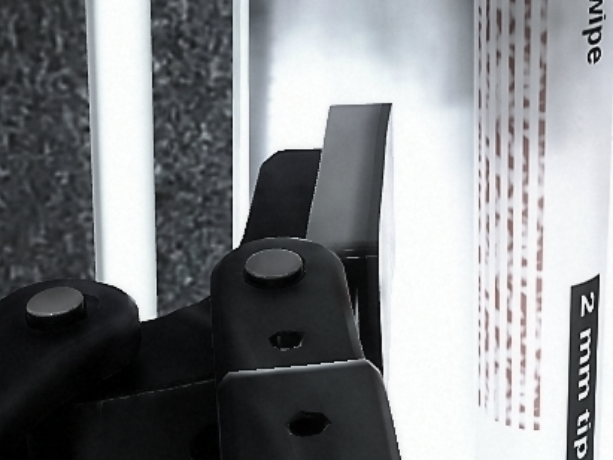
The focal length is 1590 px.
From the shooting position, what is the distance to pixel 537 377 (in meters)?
0.213

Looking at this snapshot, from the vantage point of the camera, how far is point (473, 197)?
21.8 cm

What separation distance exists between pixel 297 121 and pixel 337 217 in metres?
0.054

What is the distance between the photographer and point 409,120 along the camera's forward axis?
8.28 inches

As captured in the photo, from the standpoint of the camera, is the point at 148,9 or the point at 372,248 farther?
the point at 148,9

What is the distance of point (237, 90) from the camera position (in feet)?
0.649

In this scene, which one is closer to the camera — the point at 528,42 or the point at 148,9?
the point at 528,42

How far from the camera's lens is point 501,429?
219mm

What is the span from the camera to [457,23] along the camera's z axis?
0.206 meters

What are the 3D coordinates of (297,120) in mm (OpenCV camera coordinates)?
(-1, -14, 206)

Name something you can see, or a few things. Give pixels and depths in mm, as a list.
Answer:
- white marker (531,366): 212 mm

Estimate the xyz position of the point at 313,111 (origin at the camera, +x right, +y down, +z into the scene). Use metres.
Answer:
(0.001, -0.015, 0.206)

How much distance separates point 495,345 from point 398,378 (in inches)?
0.75

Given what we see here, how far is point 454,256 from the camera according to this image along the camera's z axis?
8.71 inches

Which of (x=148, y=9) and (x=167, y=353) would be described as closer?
(x=167, y=353)

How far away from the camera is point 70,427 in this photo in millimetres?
137
